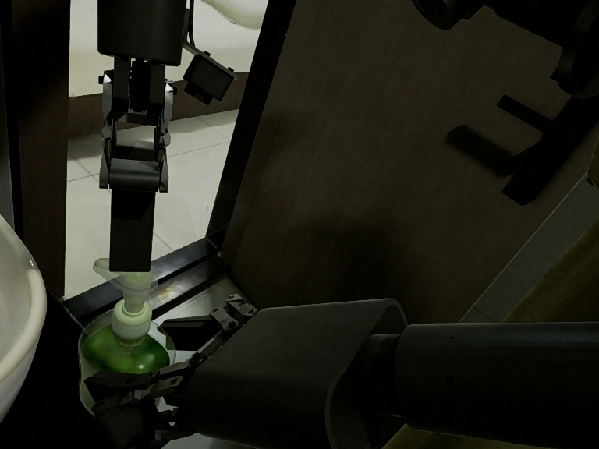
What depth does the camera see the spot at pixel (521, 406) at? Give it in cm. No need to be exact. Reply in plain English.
I'd estimate 16 cm.
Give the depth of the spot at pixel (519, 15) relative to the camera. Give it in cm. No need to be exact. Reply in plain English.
Close to 50 cm.
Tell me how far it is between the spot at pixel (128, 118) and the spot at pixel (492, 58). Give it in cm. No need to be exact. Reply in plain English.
roughly 77 cm
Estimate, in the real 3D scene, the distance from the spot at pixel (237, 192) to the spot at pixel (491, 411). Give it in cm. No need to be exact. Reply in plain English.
I'd say 128 cm.
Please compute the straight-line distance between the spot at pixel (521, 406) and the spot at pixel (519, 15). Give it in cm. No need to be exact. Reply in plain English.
The distance is about 48 cm.
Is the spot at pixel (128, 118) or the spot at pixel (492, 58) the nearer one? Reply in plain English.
Going with the spot at pixel (128, 118).
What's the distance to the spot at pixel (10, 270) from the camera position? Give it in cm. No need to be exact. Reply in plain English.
30 cm.
